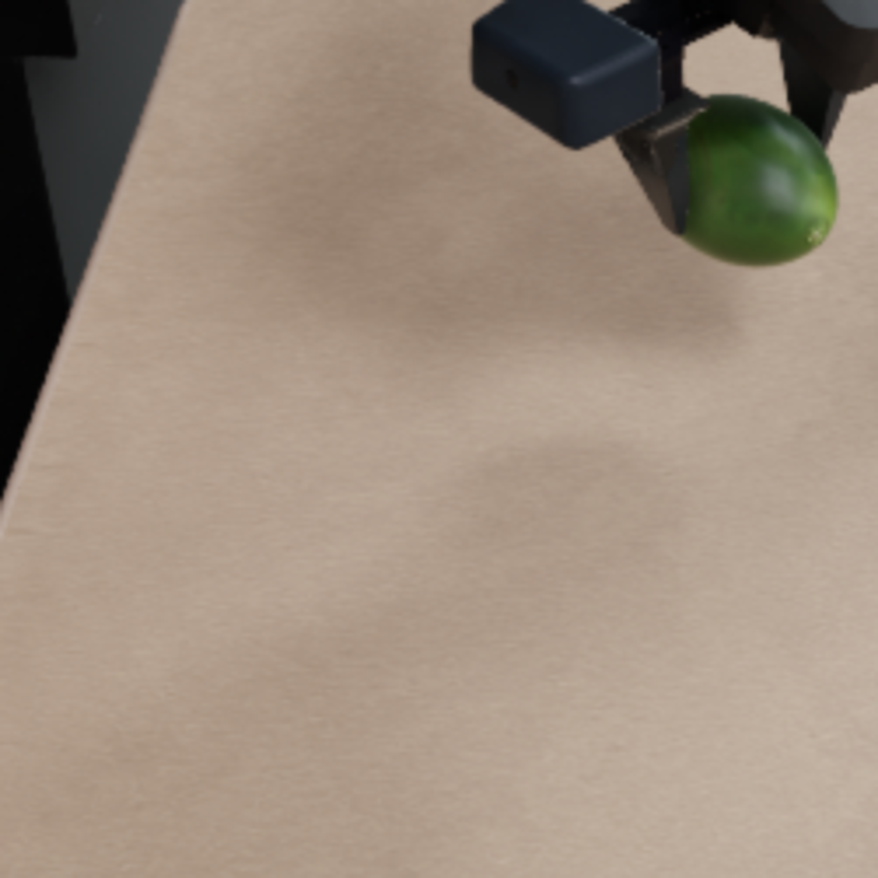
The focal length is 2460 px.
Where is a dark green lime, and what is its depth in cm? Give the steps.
Location: (778, 176)
Edges: (756, 269), (766, 101)
Apparent span = √((766 - 756)² + (269 - 101)²) = 168 px
Actual span ≈ 5.9 cm
Depth = focal length × actual span / apparent span = 2460 × 5.9 / 168 = 86.4 cm
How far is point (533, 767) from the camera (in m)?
0.774
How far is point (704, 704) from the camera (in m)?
0.791
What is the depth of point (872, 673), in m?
0.797
